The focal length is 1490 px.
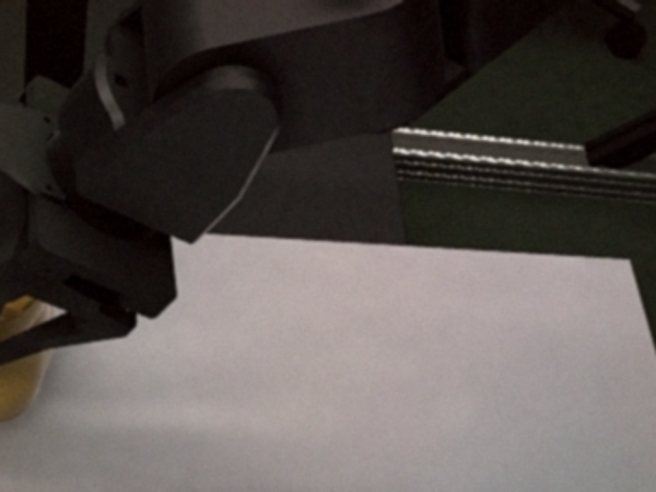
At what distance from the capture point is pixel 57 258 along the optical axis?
568mm

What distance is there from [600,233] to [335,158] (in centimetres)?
50.4

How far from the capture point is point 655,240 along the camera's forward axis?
1.912 metres

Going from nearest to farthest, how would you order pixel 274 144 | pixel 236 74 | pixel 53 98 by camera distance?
pixel 236 74 < pixel 274 144 < pixel 53 98

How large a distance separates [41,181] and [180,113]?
74 mm

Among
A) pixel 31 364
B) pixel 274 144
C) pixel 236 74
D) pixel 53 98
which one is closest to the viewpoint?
pixel 236 74

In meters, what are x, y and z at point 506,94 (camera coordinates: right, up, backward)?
(0.249, 0.211, -2.069)

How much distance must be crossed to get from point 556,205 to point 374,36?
55.62 inches

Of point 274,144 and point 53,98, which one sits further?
point 53,98

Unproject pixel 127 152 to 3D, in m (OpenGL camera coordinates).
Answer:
(-0.074, 0.034, -0.552)

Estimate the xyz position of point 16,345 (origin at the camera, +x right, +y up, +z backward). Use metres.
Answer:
(-0.132, -0.042, -0.637)

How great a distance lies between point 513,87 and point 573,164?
0.217 meters

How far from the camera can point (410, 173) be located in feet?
6.222

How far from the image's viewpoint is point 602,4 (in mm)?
2127

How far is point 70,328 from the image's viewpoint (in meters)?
0.626

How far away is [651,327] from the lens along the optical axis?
5.910 ft

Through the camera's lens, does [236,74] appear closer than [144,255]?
Yes

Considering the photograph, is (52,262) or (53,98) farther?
(53,98)

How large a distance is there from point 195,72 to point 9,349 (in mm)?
169

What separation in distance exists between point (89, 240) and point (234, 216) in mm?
871

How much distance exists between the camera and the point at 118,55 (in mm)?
586

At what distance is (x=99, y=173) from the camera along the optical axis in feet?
1.831

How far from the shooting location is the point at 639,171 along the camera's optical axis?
1.921m
